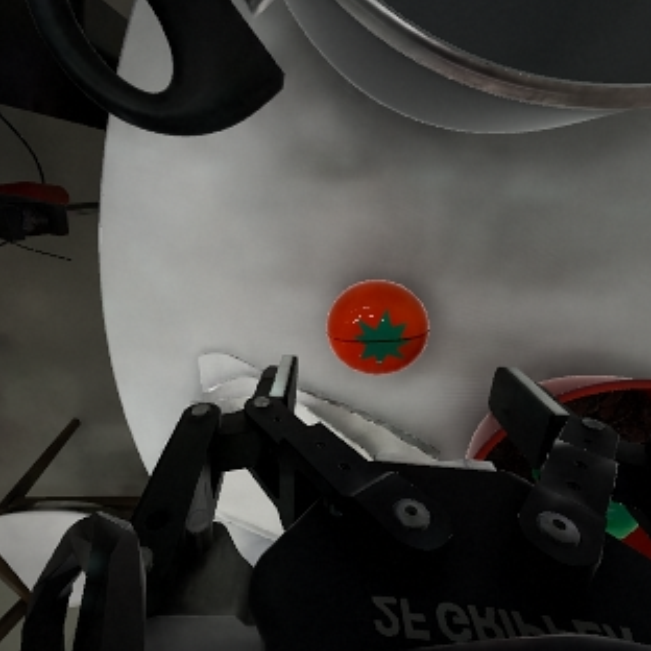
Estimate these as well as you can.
1. Judging by the image, how wide do you think the toy tomato is?
5.7 centimeters
